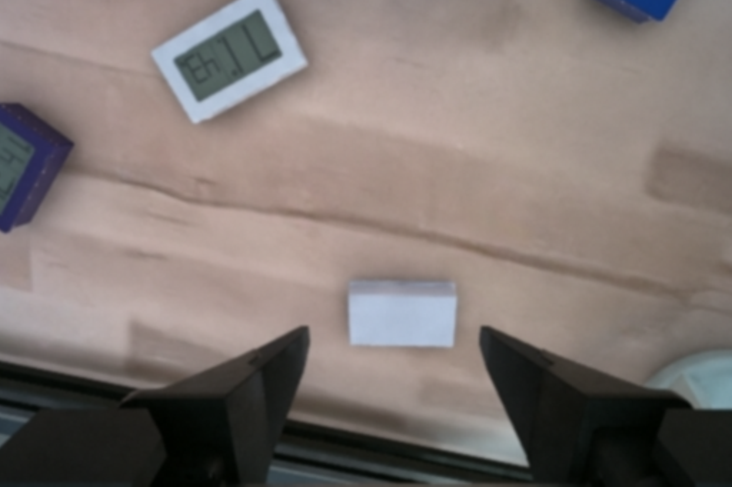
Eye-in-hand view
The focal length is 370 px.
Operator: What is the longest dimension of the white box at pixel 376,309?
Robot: 5.5 centimeters
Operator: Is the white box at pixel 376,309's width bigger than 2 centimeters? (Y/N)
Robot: Y
